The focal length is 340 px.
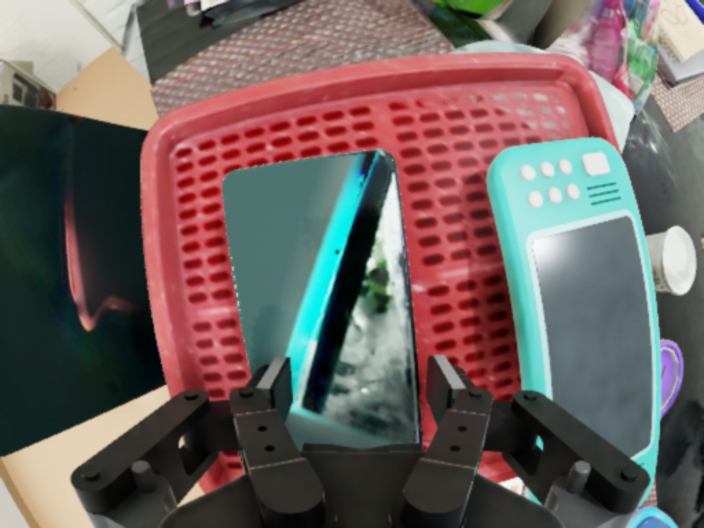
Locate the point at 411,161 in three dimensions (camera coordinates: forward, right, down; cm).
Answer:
(17.1, 3.1, -5.3)

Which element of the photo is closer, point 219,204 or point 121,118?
point 219,204

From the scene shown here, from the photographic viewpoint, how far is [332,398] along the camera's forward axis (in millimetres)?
145

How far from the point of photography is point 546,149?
142 millimetres

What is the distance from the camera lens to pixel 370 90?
170mm

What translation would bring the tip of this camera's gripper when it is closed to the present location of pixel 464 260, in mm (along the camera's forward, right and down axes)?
(20, 53, -53)

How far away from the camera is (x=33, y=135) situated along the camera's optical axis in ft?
1.019

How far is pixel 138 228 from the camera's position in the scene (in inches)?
18.79

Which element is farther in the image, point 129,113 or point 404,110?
point 129,113

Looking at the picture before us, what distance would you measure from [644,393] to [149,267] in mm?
270

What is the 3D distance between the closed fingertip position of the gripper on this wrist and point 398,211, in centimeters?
7.5

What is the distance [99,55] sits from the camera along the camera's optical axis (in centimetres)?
115.6

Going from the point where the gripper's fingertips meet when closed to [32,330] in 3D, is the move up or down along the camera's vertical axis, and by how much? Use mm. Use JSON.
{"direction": "down", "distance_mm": 21}

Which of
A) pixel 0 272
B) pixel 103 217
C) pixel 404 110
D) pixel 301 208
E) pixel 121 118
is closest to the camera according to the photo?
pixel 301 208

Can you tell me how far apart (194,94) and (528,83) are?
1.009 ft

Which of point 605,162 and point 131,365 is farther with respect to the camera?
point 131,365

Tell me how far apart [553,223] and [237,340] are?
0.549 feet

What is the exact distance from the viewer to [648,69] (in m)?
0.222

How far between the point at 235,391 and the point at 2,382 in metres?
0.320

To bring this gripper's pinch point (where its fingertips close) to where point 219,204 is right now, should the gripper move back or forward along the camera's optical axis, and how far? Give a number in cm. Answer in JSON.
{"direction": "forward", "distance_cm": 2.7}

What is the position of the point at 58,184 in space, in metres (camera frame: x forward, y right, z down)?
(0.342, -0.406, -0.109)

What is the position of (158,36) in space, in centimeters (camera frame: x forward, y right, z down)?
(30.8, -23.7, -27.9)

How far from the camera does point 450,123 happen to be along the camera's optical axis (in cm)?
17.0

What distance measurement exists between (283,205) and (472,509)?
123 millimetres

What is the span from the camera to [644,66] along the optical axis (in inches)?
8.69

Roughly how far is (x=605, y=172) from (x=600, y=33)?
209 millimetres

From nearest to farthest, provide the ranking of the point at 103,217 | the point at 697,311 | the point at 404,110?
the point at 404,110 < the point at 697,311 < the point at 103,217
